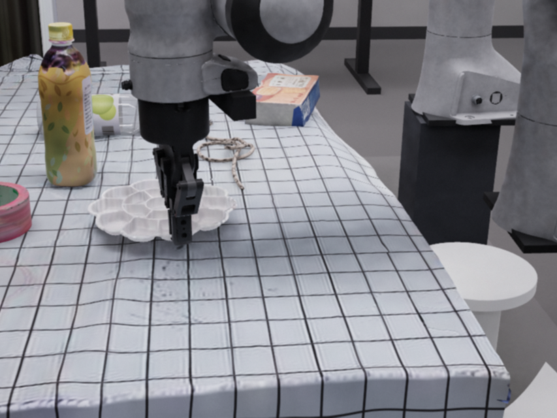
Q: Point 521,243: how much farther than point 38,350 in cm?
A: 22.2 cm
Q: Point 31,124: how much farther than point 104,228 in cm?
A: 45.6 cm
Q: Between point 439,377 and point 109,202, which is nearer the lens?
A: point 439,377
Q: Estimate depth: the yellow-brown bottle at 79,168. [cm]
A: 118.3 cm
Q: How far is point 439,377 located from the rope at 243,143 in cm?
A: 62.8 cm
